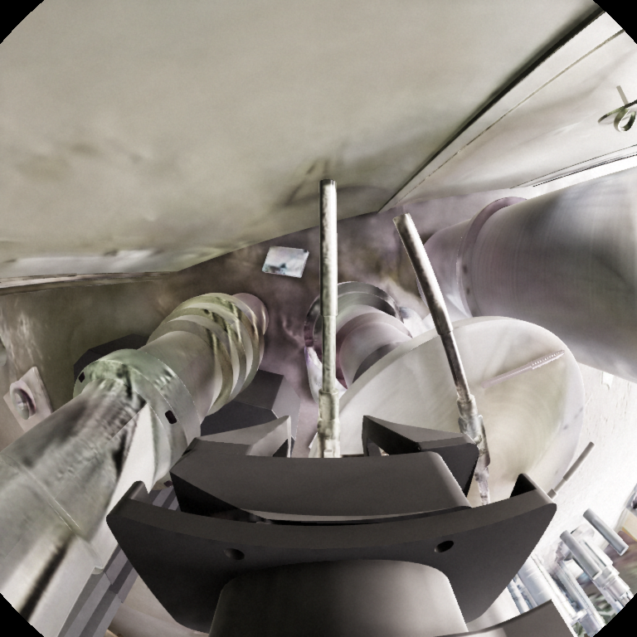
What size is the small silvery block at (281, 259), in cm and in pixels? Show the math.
True span ≈ 10.1 cm
Edge pixels: (266, 258), (305, 263)
Span in pixels = sqrt((305 - 266)^2 + (263 - 258)^2) = 39 px
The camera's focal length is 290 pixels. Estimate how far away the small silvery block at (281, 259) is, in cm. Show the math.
Distance = focal length * true span / span in pixels = 290 * 10.1 / 39 = 75.1 cm
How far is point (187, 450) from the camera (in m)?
0.067
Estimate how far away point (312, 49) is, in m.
0.102
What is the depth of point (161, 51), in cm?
7.2
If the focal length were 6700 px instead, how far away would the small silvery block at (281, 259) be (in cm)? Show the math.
Distance = focal length * true span / span in pixels = 6700 * 10.1 / 39 = 1735.1 cm
